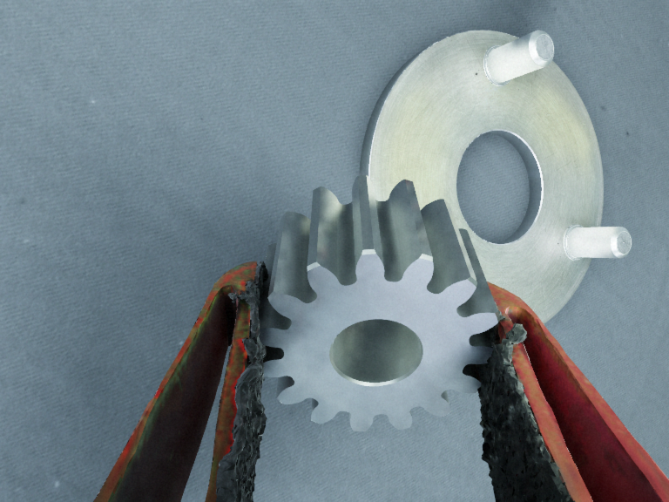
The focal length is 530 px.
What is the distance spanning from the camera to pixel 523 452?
7.1cm

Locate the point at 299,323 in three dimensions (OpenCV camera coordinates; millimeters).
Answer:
(-6, 12, 86)

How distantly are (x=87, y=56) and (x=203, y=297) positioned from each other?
0.09 m

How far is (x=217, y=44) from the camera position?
186mm

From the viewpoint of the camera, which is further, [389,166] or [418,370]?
[389,166]

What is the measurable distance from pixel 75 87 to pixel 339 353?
12.9cm

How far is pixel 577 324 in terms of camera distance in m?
0.27

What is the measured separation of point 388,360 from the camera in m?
0.10

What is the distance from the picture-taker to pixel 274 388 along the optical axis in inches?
7.78

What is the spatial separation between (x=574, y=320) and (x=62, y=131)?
9.60 inches

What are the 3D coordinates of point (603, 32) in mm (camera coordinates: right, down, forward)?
(140, -114, 276)

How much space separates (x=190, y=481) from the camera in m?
0.18

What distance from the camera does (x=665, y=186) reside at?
0.993 feet

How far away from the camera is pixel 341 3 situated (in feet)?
0.68

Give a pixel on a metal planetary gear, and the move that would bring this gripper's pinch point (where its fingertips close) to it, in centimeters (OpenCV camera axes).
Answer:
(340, 295), offset (-0.6, -0.3, -2.5)

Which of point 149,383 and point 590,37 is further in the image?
point 590,37

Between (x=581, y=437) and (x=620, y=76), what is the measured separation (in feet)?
0.88

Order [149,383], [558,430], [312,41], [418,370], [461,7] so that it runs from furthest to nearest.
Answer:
[461,7] > [312,41] > [149,383] > [418,370] > [558,430]
